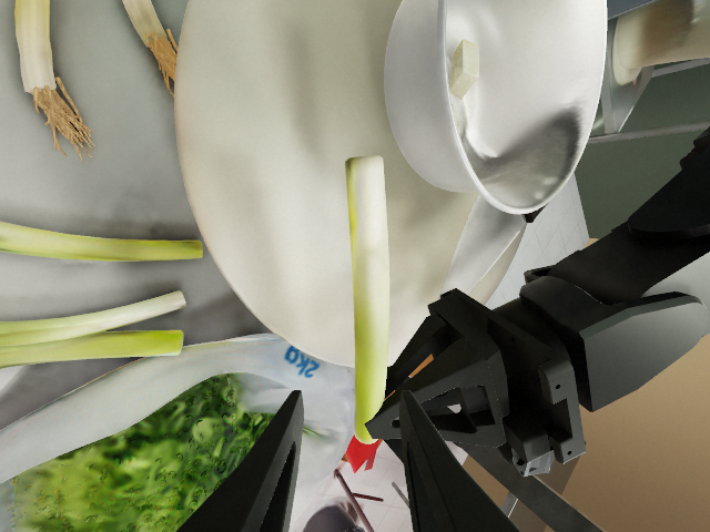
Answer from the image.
**Question:** In the tool frame, what's the up/down move from the current aim to the tofu cube @ x=459, y=72? Reply in plain English.
**Answer:** That's 5.0 inches up, gripper frame.

**Question:** The green onion @ x=145, y=29 is the target. How far do I shift sideways and vertically to align? Reply in plain English.
**Answer:** Shift 5.6 inches to the left and 5.9 inches up.

**Question:** What 3D move, in the hand's own frame, puts the fingertips on the stalk @ x=365, y=206? Reply in plain English.
**Answer:** The move is 0.2 inches to the right, 2.3 inches up and 2.2 inches forward.

**Question:** Point x=103, y=12 - right of the hand or not? (yes/no)
**Answer:** No.

**Question:** sideways + vertical offset from gripper axis to point x=494, y=34
Reply in plain English.
**Answer:** Shift it 4.5 inches to the right and 6.2 inches up.

**Question:** How far does the tofu cube @ x=459, y=72 sit to either side of the jaws? Reply in plain English.
**Answer:** It's 3.2 inches to the right.

**Question:** Does point x=572, y=391 lie closer than 9 inches to the tips of the claw? (yes/no)
**Answer:** Yes.

**Question:** If the end effector travels 10 inches straight along where it's pointed, does it stop short of the green onion @ x=145, y=29? (yes/no)
**Answer:** No.

